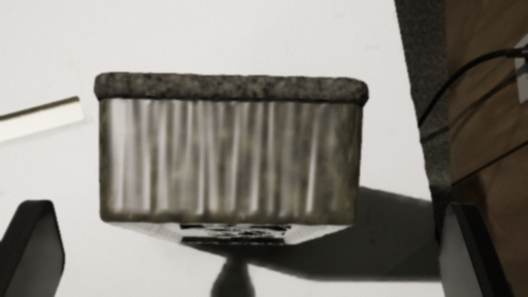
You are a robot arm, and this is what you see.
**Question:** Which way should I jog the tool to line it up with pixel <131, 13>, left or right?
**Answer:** Easy: left.

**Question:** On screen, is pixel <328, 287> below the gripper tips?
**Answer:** Yes.

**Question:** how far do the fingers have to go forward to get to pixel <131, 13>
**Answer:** 125 millimetres from the fingertips.

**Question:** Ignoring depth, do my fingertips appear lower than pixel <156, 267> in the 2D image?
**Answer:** No.

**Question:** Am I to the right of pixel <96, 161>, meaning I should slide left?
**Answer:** yes

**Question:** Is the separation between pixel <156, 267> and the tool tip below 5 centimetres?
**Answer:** no

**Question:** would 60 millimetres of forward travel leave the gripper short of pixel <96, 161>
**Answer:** yes

